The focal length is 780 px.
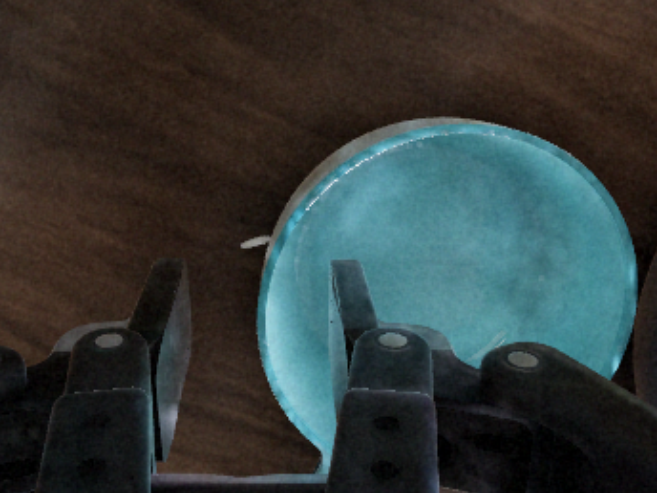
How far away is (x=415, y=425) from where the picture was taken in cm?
9.1

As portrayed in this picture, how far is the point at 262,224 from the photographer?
0.192 m

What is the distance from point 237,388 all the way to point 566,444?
10.0cm

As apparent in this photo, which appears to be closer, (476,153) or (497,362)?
(497,362)

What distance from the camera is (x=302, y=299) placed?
0.637 ft

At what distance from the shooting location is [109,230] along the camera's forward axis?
185 mm

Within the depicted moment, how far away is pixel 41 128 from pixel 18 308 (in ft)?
0.144

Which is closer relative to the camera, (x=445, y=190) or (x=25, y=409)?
(x=25, y=409)

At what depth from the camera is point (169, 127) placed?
0.599ft

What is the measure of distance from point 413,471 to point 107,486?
0.105 feet

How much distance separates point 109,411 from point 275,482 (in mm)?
22

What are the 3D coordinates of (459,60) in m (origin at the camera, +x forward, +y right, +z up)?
(0.194, 0.032, 0.046)

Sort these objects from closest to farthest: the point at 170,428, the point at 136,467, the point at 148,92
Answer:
the point at 136,467 < the point at 170,428 < the point at 148,92

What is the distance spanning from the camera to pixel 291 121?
0.618 feet

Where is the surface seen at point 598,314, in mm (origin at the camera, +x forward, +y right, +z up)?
(182, 62, -15)

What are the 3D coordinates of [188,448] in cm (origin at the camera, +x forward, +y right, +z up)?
(20.2, -3.7, -5.3)

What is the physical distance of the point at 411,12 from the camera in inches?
7.42

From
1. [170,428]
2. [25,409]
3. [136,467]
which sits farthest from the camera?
[170,428]

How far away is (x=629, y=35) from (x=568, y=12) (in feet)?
0.058

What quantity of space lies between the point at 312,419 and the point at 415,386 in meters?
0.073

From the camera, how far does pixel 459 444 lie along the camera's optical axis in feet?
0.386

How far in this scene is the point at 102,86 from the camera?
0.178m

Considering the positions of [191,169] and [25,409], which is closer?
[25,409]
